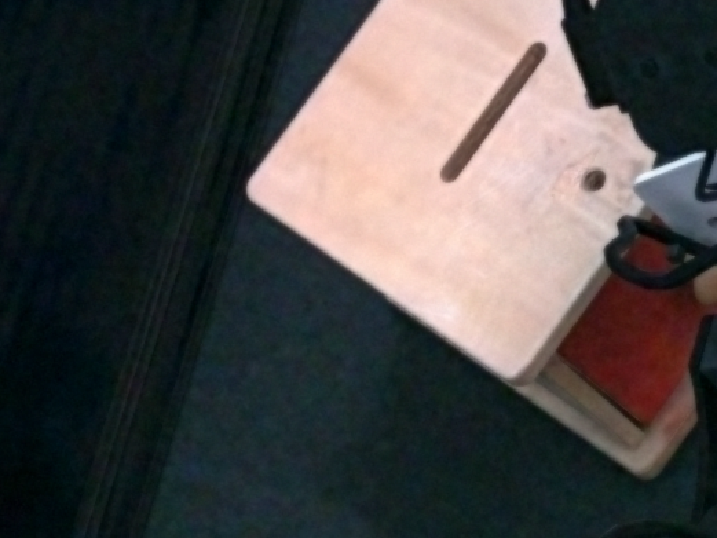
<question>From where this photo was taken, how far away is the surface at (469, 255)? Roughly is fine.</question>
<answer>The surface at (469, 255) sits about 1.1 meters away.</answer>
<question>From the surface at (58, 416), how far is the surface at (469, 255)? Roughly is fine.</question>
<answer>approx 0.2 meters</answer>
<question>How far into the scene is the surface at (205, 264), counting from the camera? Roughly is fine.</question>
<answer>Its depth is about 1.3 meters.</answer>
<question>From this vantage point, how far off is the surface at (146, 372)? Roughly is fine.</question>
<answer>I'd estimate 1.3 meters.</answer>
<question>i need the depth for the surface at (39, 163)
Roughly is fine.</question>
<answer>Looks like 1.2 meters.</answer>
